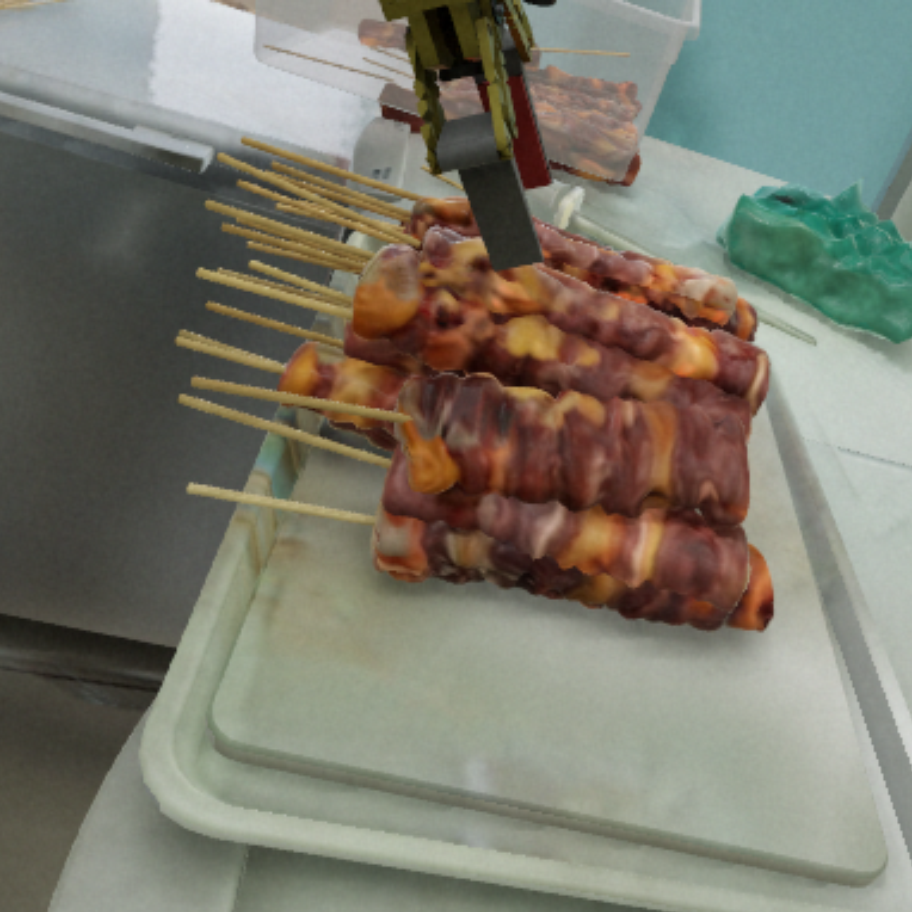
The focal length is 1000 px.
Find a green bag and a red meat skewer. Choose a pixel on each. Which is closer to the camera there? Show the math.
Green bag: at (817, 254), depth ≈ 96.1 cm
Red meat skewer: at (650, 342), depth ≈ 51.3 cm
Compare the depths: 51.3 < 96.1
Answer: red meat skewer
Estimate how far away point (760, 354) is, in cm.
53.7
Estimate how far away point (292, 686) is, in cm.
40.0
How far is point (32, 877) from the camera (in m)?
1.284
